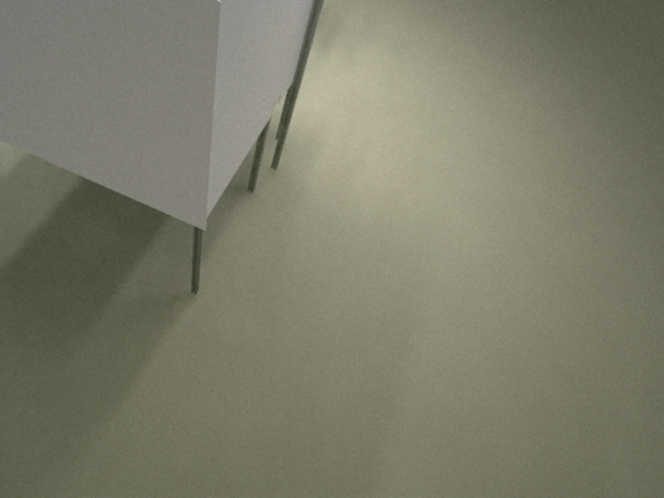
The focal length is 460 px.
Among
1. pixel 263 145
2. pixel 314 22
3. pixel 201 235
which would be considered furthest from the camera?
pixel 263 145

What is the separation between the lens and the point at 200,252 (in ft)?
6.893

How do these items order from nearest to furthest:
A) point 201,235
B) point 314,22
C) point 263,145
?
1. point 201,235
2. point 314,22
3. point 263,145

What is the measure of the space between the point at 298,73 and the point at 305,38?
8.23 inches

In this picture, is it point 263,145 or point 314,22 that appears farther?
point 263,145

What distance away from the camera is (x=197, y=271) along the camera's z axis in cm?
222.3

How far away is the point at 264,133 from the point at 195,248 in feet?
2.484

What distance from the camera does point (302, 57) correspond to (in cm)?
230.1

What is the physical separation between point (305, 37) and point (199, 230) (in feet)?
3.488

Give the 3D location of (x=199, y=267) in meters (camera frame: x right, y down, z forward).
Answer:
(-0.640, 0.090, 2.222)

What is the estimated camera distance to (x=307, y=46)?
223.1cm

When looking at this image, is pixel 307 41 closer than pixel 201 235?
No

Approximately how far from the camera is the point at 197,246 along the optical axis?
2023 mm

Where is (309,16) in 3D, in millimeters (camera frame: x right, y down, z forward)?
(-101, -1062, 2109)

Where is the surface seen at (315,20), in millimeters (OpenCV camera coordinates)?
(-77, -1049, 2115)

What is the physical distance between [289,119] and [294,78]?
0.927 feet

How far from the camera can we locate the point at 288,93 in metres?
2.811

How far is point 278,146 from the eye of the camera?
2846 mm

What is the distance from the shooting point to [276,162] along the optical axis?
9.670 feet

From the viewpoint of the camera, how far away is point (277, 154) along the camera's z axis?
2.906 metres

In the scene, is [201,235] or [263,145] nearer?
[201,235]

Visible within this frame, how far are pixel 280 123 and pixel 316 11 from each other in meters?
0.995

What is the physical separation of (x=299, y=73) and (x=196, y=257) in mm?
1081
